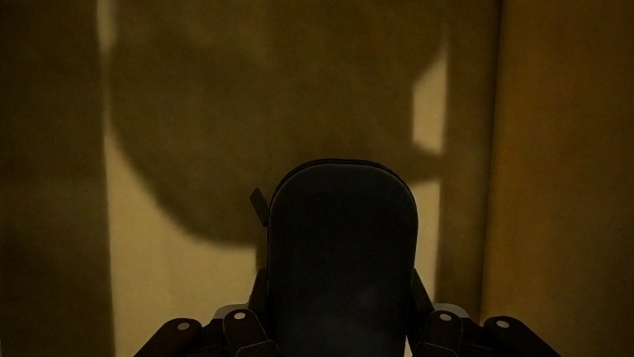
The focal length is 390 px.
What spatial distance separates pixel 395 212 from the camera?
0.148 m

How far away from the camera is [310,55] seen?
22.1cm

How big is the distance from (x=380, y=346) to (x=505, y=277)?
8.2cm

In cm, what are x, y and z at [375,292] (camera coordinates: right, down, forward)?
(2.3, 4.5, 15.4)

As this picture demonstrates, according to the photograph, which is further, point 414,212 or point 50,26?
point 50,26

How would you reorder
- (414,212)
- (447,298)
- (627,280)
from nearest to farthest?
(627,280), (414,212), (447,298)

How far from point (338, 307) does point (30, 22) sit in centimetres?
23.6

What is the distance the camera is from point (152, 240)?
0.239 metres

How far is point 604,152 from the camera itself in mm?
127

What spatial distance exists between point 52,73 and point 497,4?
0.255 meters

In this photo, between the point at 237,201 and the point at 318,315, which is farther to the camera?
the point at 237,201

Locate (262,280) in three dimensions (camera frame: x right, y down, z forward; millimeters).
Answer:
(-23, 43, 167)

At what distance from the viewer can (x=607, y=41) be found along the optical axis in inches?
4.99

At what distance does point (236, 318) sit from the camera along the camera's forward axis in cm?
13.6

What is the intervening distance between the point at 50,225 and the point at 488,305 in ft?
0.868

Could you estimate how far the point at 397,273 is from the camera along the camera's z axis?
15.3 centimetres

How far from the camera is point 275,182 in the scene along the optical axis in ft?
0.757
